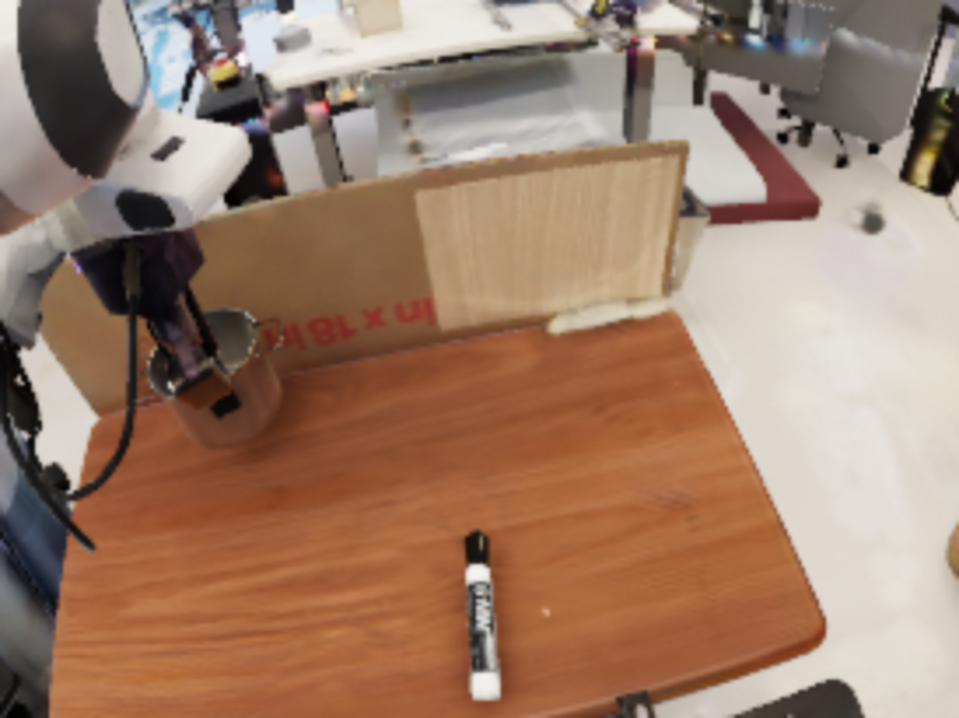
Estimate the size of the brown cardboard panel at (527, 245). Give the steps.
Actual size ~ 21.3 cm
Endpoints: (427, 260), (668, 225)
Size in pixels = sqrt((668 - 427)**2 + (260 - 225)**2) = 244 px
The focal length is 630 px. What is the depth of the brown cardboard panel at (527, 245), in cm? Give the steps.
Depth = focal length * actual size / size in pixels = 630 * 21.3 / 244 = 55.0 cm
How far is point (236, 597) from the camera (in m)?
0.418
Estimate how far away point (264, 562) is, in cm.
43.7
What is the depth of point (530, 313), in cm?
58.7
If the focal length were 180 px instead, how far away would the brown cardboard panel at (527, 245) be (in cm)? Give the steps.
Depth = focal length * actual size / size in pixels = 180 * 21.3 / 244 = 15.7 cm
